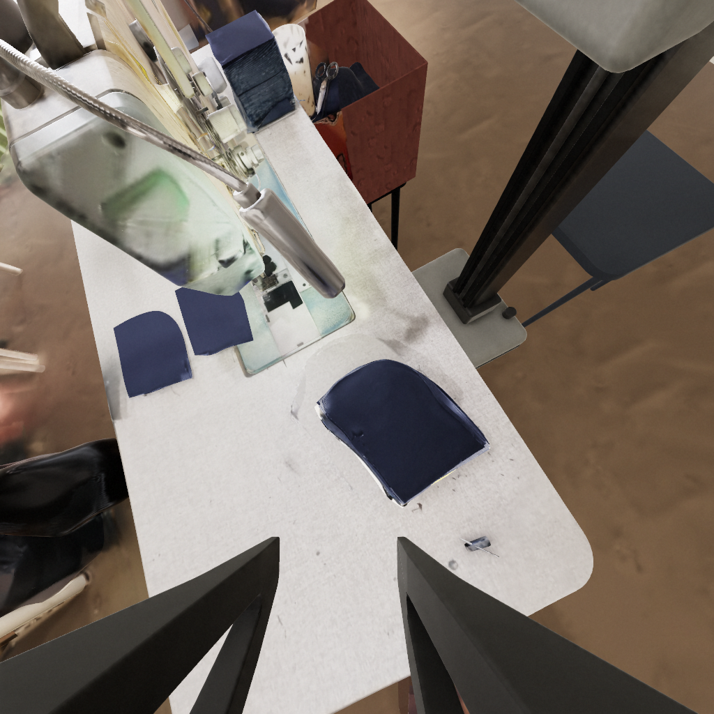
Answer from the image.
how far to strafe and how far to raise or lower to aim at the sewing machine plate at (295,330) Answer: 3 inches left and 5 inches up
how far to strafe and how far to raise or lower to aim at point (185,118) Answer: 6 inches left and 11 inches up
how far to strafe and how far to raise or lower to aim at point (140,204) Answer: 6 inches left and 7 inches up
